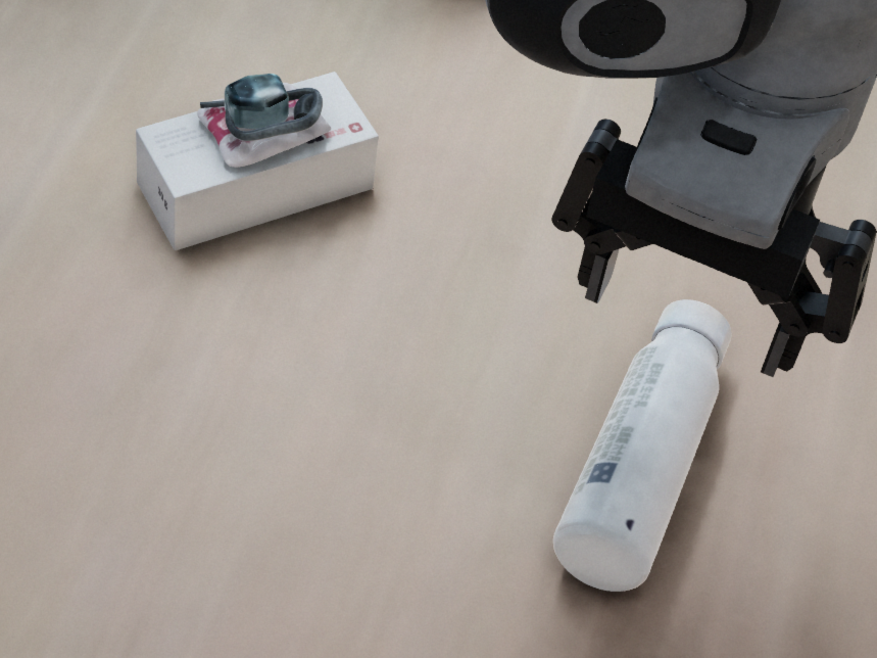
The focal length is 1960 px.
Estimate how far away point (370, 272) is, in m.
1.126
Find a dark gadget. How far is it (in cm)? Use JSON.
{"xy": [266, 92], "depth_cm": 110.8}
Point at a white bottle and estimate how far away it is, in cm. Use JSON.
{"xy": [616, 546], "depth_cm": 95.5}
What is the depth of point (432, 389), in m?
1.070
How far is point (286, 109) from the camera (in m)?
1.114
